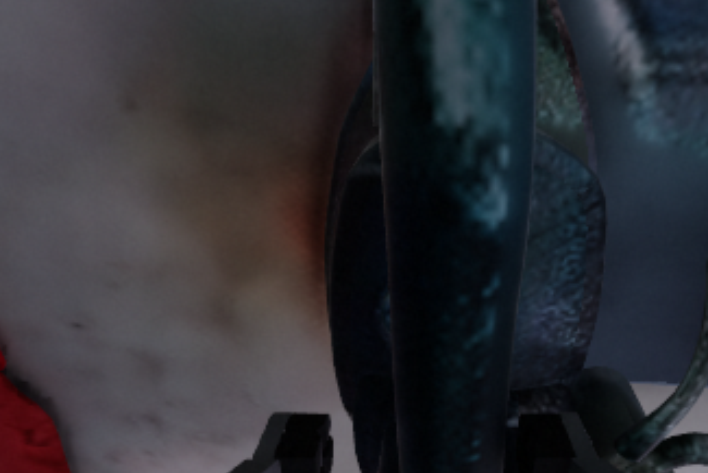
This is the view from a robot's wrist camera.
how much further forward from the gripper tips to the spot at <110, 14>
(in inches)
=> Approx. 4.5 inches
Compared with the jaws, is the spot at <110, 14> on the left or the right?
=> Left
